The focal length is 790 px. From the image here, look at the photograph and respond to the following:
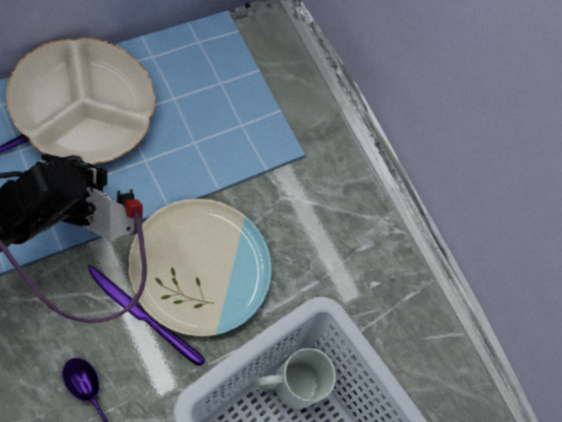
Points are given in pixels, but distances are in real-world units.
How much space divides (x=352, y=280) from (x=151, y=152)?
1.197ft

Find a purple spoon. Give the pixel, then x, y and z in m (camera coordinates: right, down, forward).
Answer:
[76,380], at (-0.278, 0.230, 1.070)

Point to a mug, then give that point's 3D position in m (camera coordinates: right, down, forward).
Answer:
(297,388), at (0.023, 0.251, 1.118)

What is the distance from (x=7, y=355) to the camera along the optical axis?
3.496 feet

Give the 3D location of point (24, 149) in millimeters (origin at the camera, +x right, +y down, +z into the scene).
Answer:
(-384, -92, 1175)

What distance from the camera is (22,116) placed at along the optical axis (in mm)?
1176

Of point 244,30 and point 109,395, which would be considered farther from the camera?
point 244,30

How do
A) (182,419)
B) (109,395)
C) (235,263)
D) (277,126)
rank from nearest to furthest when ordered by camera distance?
(182,419), (109,395), (235,263), (277,126)

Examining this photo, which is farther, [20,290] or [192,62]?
[192,62]

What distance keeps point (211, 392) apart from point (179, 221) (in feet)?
0.942

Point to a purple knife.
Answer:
(183,346)

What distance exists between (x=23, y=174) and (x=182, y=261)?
293 mm

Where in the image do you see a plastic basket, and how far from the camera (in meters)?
(260, 348), 1.022 meters

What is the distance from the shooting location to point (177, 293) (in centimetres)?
113.9

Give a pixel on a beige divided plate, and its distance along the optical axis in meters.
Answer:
(86, 113), 1.202 meters

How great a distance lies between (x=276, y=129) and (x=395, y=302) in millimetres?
330

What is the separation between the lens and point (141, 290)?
39.42 inches

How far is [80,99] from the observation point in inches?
46.80

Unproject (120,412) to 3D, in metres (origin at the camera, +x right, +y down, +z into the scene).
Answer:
(-0.217, 0.273, 1.068)

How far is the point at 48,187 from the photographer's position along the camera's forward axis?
35.28 inches

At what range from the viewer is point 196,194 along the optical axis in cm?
120.3

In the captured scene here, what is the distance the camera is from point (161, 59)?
127.6 centimetres
